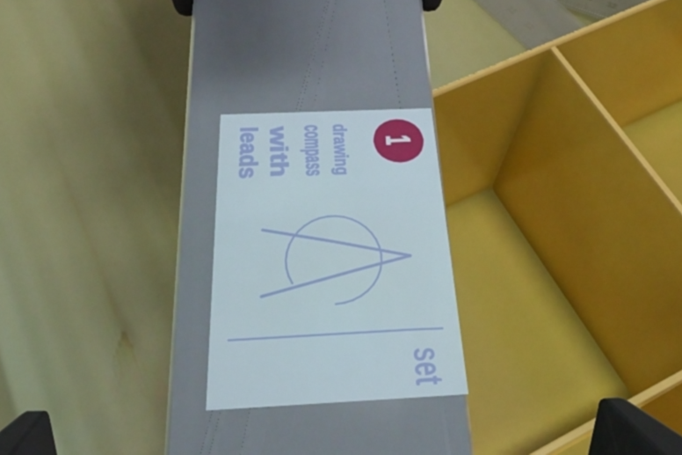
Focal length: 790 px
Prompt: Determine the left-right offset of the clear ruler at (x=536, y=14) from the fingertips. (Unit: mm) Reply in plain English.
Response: Taken left-right from the claw, the clear ruler at (x=536, y=14) is located 97mm right.

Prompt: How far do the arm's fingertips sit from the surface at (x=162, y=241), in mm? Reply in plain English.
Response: The separation between the fingertips and the surface at (x=162, y=241) measures 174mm.

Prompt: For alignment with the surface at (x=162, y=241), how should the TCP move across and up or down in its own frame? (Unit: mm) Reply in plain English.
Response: To center the surface at (x=162, y=241) on the tool axis, the gripper moves 49mm left and 63mm down.

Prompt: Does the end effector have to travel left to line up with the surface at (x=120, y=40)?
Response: Yes.

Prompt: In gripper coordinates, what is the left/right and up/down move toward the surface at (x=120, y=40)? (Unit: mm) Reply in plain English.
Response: To line the gripper up with the surface at (x=120, y=40) in its own frame, it should move 72mm left and 14mm down.

